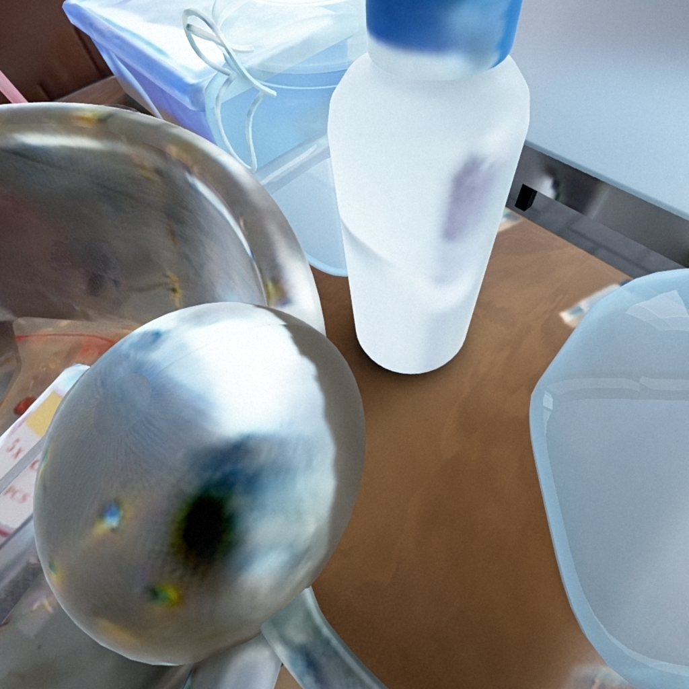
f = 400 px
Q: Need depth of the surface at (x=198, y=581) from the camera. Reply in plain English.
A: The photo places the surface at (x=198, y=581) at a depth of 2.1 in.
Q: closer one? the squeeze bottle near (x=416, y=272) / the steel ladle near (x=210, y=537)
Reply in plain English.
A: The squeeze bottle near (x=416, y=272) and the steel ladle near (x=210, y=537) differ in depth, and the closer of them is the steel ladle.
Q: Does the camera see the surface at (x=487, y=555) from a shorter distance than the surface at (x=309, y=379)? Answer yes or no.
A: no
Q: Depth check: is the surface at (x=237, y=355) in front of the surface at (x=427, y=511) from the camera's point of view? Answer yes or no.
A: yes
